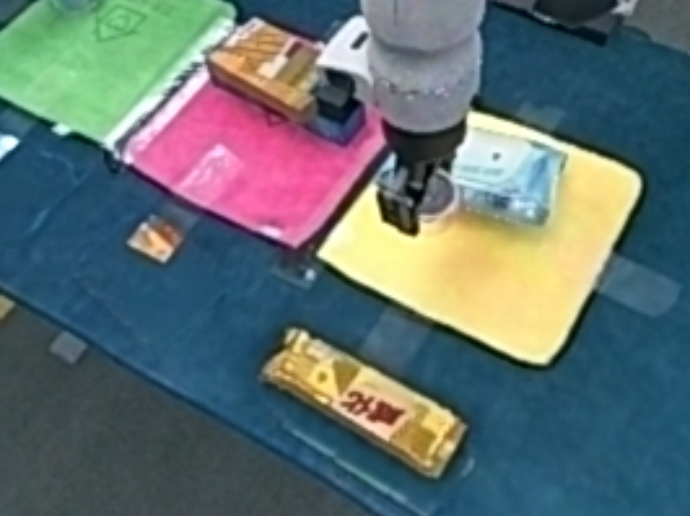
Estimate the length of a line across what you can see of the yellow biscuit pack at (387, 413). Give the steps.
Physical span ≈ 20.7 cm
Opposite edges: (275, 347), (451, 451)
Span in pixels = √((451 − 275)² + (451 − 347)²) = 204 px
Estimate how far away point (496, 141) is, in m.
0.85
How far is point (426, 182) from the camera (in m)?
0.67
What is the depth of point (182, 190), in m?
0.90
